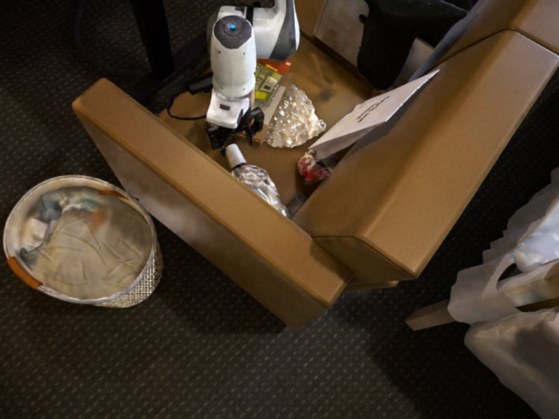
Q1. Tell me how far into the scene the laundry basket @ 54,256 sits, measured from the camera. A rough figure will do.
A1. Approximately 4 ft

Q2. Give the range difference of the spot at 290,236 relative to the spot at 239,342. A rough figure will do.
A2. Approximately -2 ft

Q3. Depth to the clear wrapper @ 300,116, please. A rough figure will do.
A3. Approximately 4 ft

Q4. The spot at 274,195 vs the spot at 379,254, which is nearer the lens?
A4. The spot at 379,254

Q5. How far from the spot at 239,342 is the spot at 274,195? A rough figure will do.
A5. Approximately 2 ft

